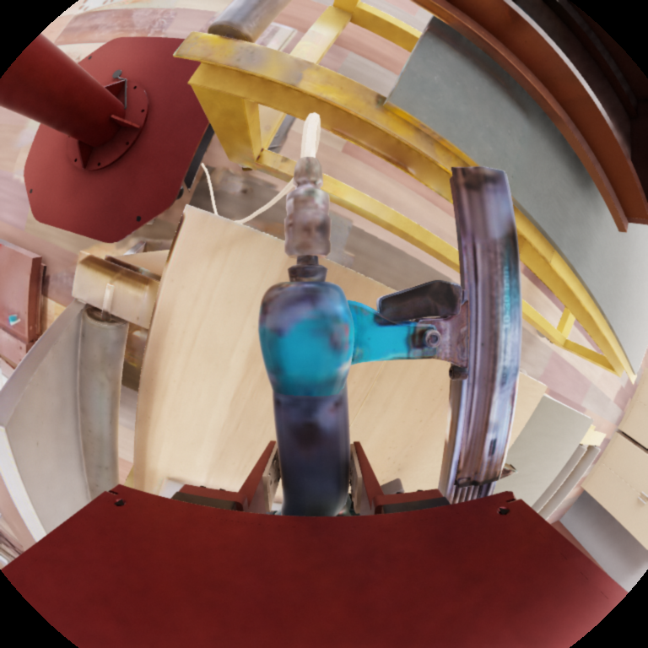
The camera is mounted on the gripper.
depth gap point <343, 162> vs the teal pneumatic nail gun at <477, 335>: 63.4 cm
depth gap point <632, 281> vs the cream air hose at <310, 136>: 25.0 cm
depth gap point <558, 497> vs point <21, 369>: 55.6 cm
